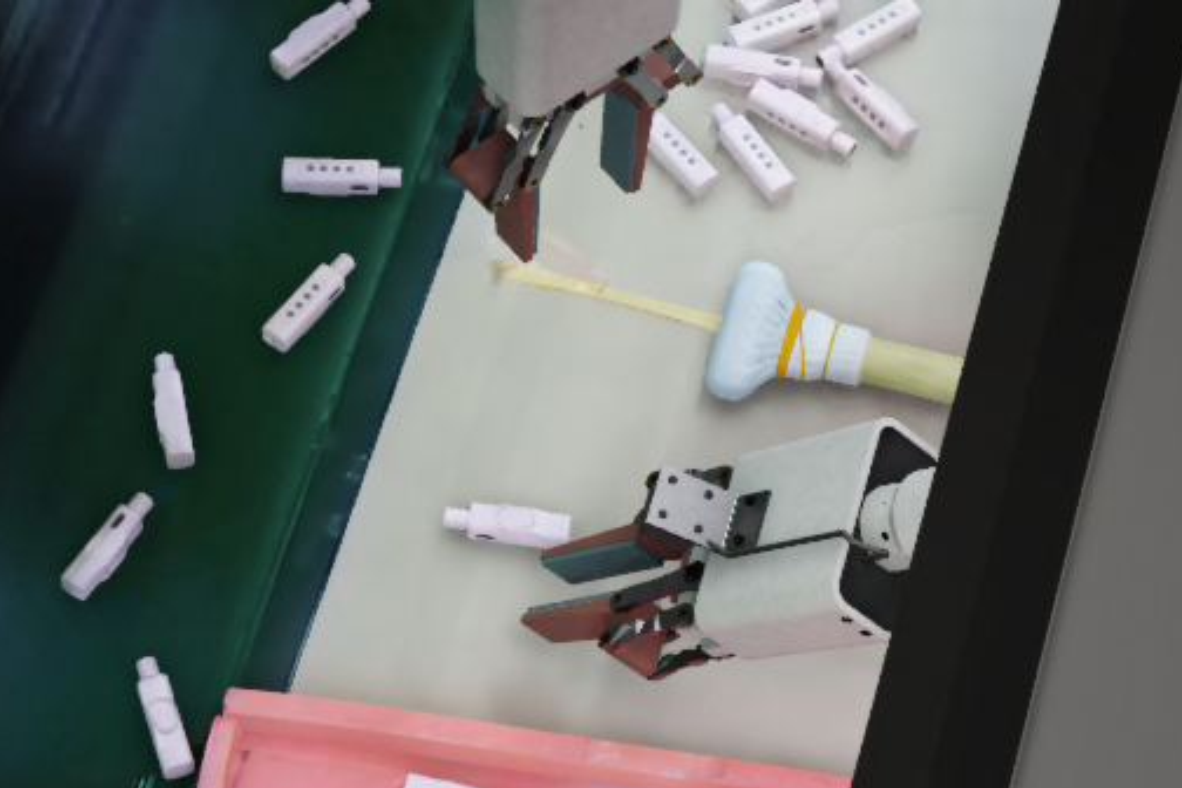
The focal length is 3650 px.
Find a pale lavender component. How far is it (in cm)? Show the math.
Location: (524, 519)
Endpoints: (443, 515), (569, 532)
Apparent size = √((569 - 443)² + (532 - 515)²) = 127 px
Actual size ≈ 5.7 cm
Depth = focal length · actual size / apparent size = 3650 · 5.7 / 127 = 163.8 cm
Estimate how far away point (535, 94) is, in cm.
144.2
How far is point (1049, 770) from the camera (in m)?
0.693
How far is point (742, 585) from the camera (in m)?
1.458
